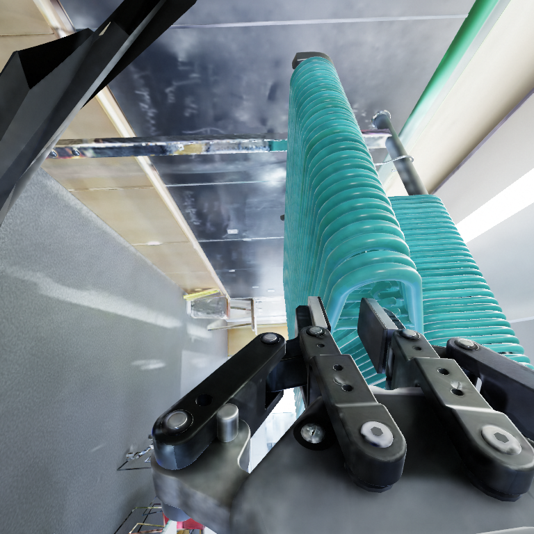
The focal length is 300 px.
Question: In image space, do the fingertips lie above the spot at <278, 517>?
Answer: Yes.

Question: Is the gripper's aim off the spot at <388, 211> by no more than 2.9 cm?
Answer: no

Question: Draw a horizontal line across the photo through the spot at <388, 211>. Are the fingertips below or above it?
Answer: The fingertips appear below the spot at <388, 211> in the photo.

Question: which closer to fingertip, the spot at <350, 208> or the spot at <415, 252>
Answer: The spot at <350, 208> sits closer.

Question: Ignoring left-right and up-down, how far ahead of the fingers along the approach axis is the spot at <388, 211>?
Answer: The spot at <388, 211> is 2.2 cm ahead.

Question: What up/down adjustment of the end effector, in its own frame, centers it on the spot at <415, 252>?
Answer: The gripper should go 1.8 cm down.

